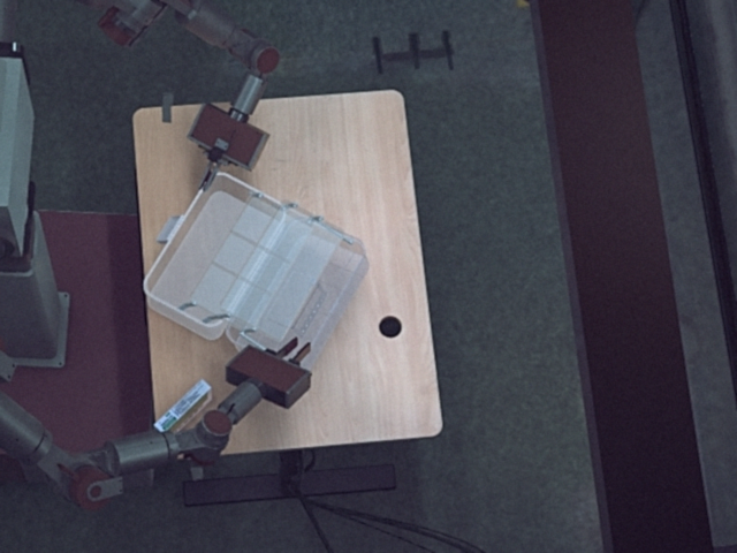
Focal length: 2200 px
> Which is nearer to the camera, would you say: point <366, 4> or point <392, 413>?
Point <392, 413> is closer.
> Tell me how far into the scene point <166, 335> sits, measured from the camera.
Depth: 4.65 meters.
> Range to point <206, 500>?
Depth: 5.13 meters.
